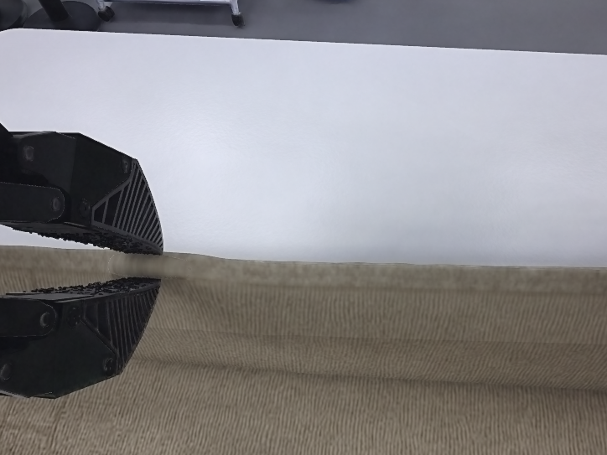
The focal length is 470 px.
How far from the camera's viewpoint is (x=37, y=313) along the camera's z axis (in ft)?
0.38

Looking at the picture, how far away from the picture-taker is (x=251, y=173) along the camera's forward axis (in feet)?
1.12

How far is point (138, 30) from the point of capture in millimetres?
1790

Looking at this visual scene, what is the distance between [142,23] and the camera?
1813 millimetres

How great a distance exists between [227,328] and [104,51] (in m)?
0.33

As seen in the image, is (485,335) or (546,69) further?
(546,69)

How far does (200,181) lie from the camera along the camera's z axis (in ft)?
1.12

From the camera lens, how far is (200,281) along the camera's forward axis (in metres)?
0.20

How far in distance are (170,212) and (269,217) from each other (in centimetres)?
7.0

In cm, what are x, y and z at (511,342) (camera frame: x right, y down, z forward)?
(9.5, 5.2, 21.4)

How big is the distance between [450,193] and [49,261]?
24.0 cm

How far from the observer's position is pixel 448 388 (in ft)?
0.80

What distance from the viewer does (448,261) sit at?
29.1 centimetres

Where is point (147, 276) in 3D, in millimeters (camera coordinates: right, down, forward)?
(-63, 20, 192)

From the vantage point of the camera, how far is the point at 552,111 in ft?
1.13

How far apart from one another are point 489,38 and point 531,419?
1.62 m

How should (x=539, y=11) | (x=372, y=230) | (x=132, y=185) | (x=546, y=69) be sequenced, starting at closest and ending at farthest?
(x=132, y=185)
(x=372, y=230)
(x=546, y=69)
(x=539, y=11)

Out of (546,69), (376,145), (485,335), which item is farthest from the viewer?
(546,69)

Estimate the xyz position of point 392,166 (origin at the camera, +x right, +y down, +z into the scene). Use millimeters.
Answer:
(63, -43, 333)

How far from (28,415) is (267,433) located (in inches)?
5.19

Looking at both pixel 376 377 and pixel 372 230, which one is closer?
pixel 376 377

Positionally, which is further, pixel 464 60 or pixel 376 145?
pixel 464 60

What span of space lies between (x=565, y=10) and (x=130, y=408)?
1.89 m
